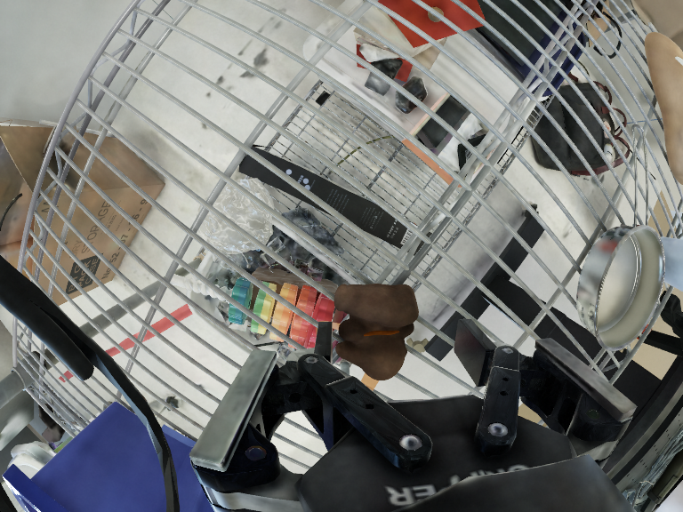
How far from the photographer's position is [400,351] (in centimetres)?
16.5

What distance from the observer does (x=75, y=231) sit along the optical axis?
164mm

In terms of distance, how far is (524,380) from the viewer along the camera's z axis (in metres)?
0.111

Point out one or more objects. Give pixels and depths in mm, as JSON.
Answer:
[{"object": "silver pan", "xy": [631, 280], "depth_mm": 177}, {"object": "brown animal toy", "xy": [369, 303], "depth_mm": 153}]

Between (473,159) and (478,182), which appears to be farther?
(473,159)

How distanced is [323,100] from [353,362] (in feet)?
2.195

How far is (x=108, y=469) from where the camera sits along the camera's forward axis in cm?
12.6

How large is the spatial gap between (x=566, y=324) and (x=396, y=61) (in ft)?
1.962

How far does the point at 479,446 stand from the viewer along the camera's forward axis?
0.217ft

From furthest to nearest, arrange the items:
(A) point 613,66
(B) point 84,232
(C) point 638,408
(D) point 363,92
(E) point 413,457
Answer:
(B) point 84,232 > (D) point 363,92 > (C) point 638,408 > (A) point 613,66 > (E) point 413,457

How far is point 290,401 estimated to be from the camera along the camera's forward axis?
0.360 feet

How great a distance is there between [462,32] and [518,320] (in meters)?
0.192

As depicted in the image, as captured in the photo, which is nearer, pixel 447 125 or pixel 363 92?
pixel 447 125

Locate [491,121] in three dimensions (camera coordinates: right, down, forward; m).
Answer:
(0.316, -0.284, 0.547)

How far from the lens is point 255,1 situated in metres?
0.135

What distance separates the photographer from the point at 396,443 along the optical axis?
6.7 cm

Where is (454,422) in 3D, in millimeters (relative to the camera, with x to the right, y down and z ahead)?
(35, 51, 80)

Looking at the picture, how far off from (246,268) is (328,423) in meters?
0.696
